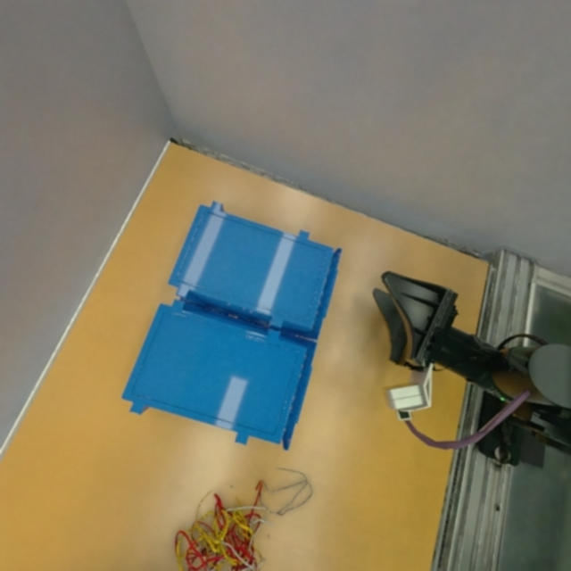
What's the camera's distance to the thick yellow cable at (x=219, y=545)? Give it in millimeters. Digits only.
350
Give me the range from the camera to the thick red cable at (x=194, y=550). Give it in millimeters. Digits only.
342
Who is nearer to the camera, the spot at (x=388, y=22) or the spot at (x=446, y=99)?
spot at (x=388, y=22)
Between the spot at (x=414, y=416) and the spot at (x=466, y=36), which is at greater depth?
spot at (x=414, y=416)
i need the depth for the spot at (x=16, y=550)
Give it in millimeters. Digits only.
357
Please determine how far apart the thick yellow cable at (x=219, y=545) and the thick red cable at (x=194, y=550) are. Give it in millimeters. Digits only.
34
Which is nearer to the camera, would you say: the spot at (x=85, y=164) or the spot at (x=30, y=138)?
spot at (x=30, y=138)
